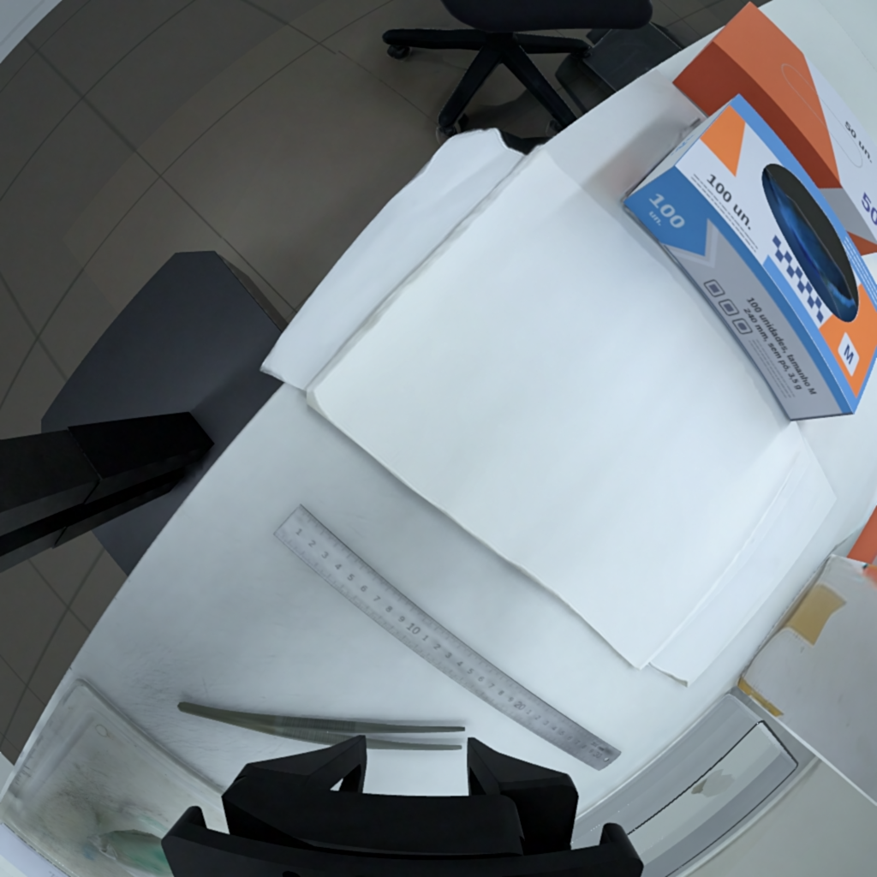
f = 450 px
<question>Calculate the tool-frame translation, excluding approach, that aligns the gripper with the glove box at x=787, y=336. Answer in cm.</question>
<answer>right 22.1 cm / up 19.5 cm</answer>
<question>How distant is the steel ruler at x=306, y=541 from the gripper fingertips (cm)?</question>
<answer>~13.2 cm</answer>
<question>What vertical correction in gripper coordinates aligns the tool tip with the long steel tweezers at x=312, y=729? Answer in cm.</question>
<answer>down 5.4 cm</answer>
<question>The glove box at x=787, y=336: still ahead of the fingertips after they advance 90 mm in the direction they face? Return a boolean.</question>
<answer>false</answer>
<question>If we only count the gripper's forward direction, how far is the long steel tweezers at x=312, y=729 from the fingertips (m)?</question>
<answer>~0.102 m</answer>
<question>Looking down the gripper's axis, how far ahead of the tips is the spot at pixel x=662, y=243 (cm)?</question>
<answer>~5.6 cm</answer>
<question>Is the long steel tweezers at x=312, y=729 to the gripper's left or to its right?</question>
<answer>left</answer>
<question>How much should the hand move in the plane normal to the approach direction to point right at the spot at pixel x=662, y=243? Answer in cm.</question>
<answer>right 14.9 cm / up 25.7 cm</answer>
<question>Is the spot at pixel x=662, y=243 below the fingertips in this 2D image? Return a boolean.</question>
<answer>false</answer>
